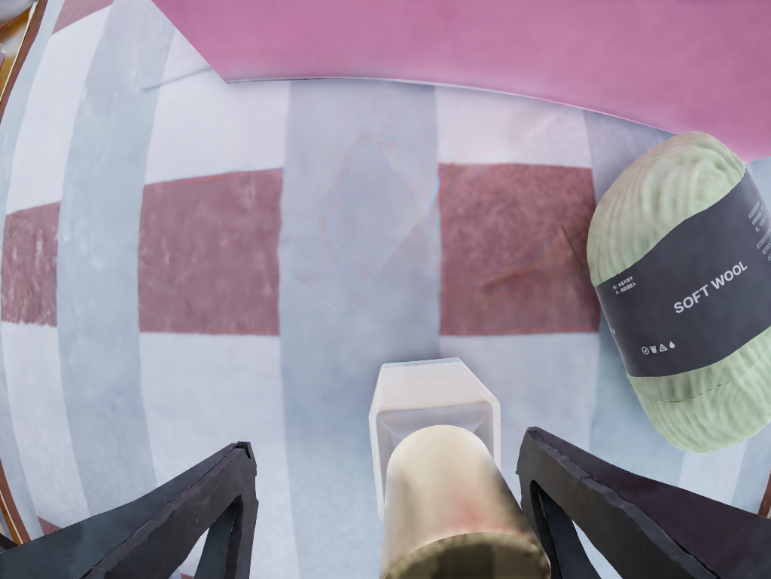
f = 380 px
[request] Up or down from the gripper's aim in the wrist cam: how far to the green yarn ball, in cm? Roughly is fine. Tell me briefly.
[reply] 4 cm up in the tool frame.
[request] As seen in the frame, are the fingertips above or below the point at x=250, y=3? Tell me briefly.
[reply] In the frame, the fingertips are below the point at x=250, y=3.
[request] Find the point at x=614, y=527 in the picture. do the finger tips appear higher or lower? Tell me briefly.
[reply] The finger tips are higher in the picture.
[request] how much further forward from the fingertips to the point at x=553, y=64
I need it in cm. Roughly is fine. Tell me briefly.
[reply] Around 7 cm to go.
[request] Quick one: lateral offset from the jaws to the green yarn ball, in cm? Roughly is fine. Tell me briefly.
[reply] I'd say 9 cm right.
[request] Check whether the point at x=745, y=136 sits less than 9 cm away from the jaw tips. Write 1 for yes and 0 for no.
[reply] 0
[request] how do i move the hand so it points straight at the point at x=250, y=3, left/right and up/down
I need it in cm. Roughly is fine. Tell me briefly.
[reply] Correction is 4 cm left and 12 cm up.
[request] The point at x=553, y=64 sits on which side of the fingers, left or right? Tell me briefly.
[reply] right
